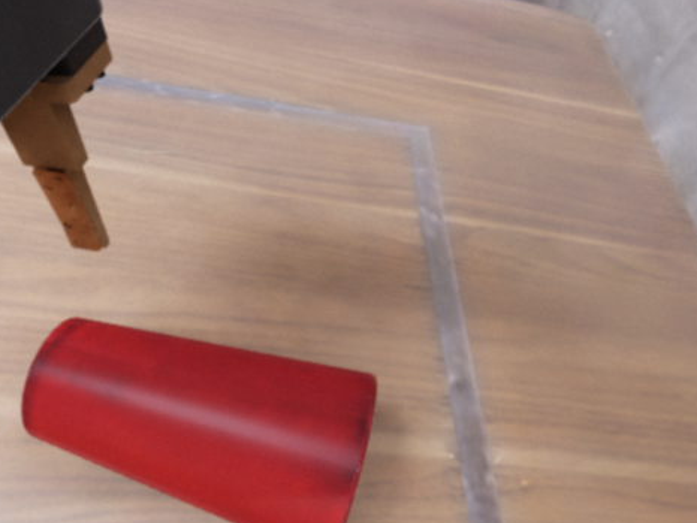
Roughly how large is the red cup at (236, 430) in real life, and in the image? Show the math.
Actual size ~ 13.5 cm
Edges: (32, 363), (361, 472)
Size in the image = sqrt((361 - 32)**2 + (472 - 363)**2) = 347 px
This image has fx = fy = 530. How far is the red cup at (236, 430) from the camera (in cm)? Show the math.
Distance from the camera = focal length * actual size / size in the image = 530 * 13.5 / 347 = 20.6 cm
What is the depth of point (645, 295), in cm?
37.3
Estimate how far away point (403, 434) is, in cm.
28.7
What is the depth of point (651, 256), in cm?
39.6
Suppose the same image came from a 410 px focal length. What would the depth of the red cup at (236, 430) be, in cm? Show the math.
Distance from the camera = focal length * actual size / size in the image = 410 * 13.5 / 347 = 16.0 cm
